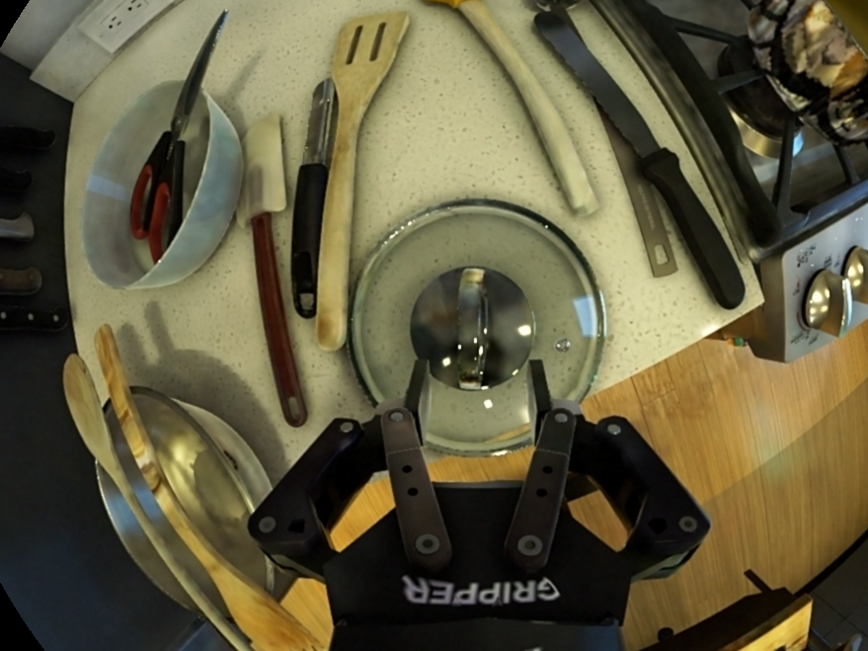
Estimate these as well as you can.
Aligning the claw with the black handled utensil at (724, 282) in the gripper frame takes 17.7cm right and 2.0cm up.
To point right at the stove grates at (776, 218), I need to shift 21.5cm right and 7.3cm up.
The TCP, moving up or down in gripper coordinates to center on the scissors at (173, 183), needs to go 10.3cm up.
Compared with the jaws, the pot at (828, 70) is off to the right.
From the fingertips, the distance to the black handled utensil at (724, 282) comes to 19.4cm.
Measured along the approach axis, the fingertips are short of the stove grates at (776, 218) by 7.5cm.
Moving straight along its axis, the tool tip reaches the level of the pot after 6.2cm.
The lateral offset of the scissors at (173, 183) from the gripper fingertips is 23.9cm left.
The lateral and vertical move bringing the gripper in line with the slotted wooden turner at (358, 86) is 9.4cm left and 15.3cm up.
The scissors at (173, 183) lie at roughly 21.3cm from the camera.
